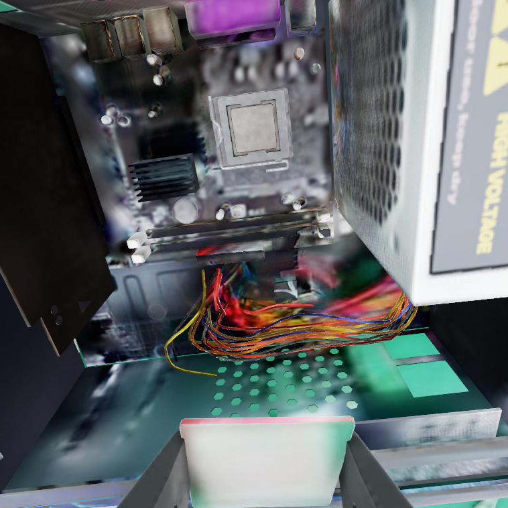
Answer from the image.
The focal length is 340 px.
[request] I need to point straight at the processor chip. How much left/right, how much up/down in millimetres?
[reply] 13mm to the left, then 65mm up
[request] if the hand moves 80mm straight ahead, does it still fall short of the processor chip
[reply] Yes
